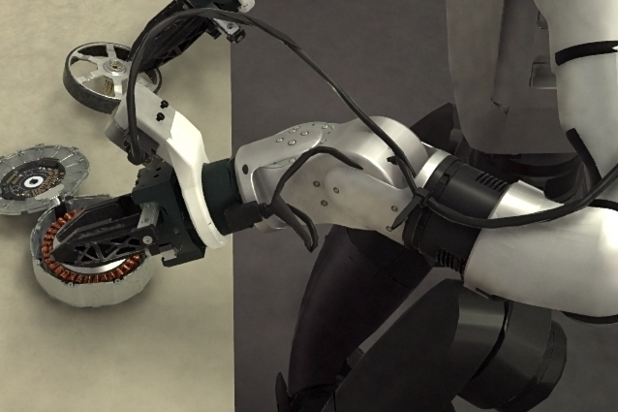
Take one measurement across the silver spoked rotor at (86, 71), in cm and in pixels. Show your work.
True span ≈ 5.1 cm
Opposite edges: (65, 66), (121, 81)
Span in pixels = sqrt((121 - 65)^2 + (81 - 66)^2) = 58 px
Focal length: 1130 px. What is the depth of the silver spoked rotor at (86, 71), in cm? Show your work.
Distance = focal length * true span / span in pixels = 1130 * 5.1 / 58 = 99.4 cm
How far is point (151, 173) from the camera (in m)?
0.753
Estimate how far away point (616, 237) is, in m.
0.607
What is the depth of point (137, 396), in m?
0.779
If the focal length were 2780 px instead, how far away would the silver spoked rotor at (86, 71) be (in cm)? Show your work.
Distance = focal length * true span / span in pixels = 2780 * 5.1 / 58 = 244.4 cm
